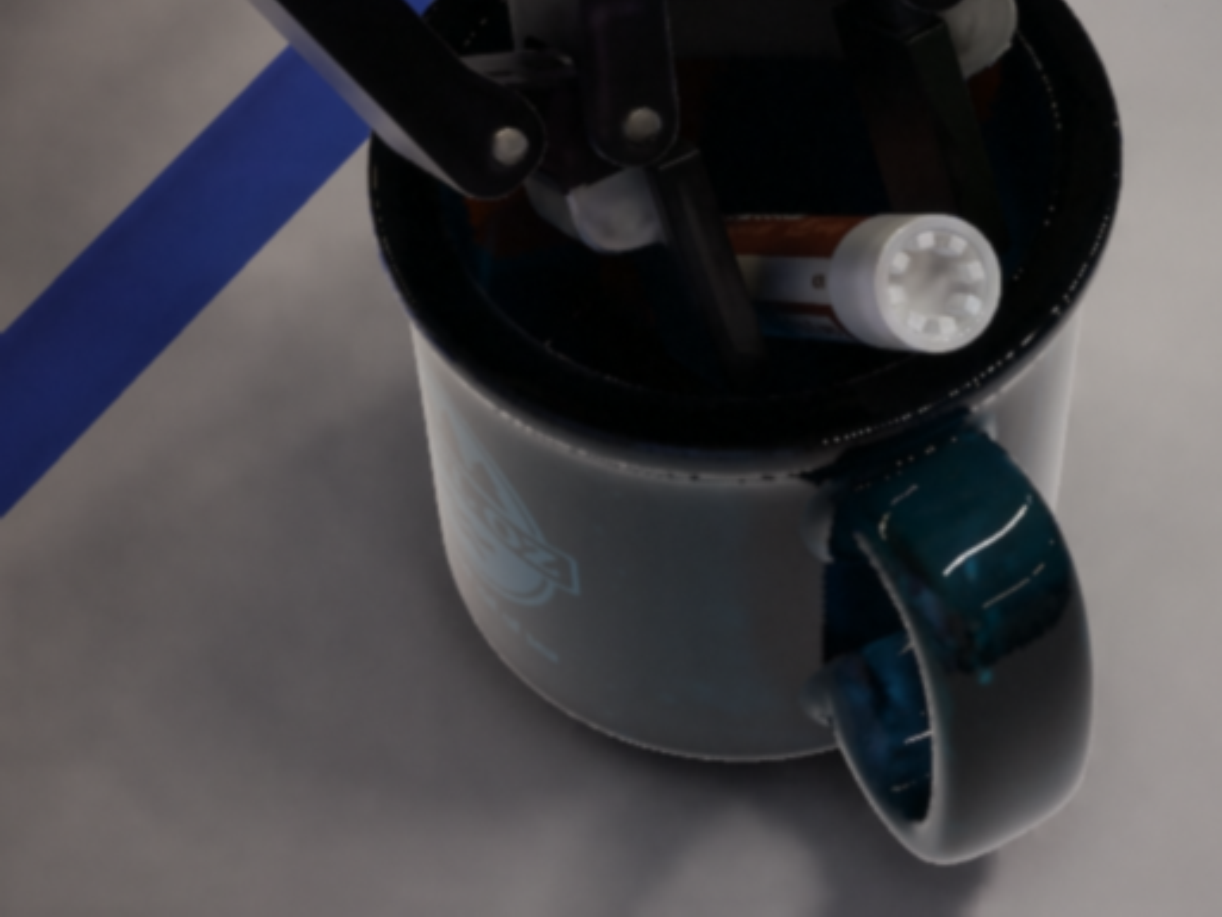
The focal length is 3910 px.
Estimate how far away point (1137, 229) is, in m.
0.645
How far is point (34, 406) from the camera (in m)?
0.628
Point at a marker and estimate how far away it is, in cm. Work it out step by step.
Location: (934, 308)
Opposite edges: (861, 216), (861, 342)
Size in the image = 342 - 216 = 126 px
Real size: about 1.7 cm
Distance from the camera = focal length * real size / size in the image = 3910 * 1.7 / 126 = 52.8 cm
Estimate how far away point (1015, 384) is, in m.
0.533
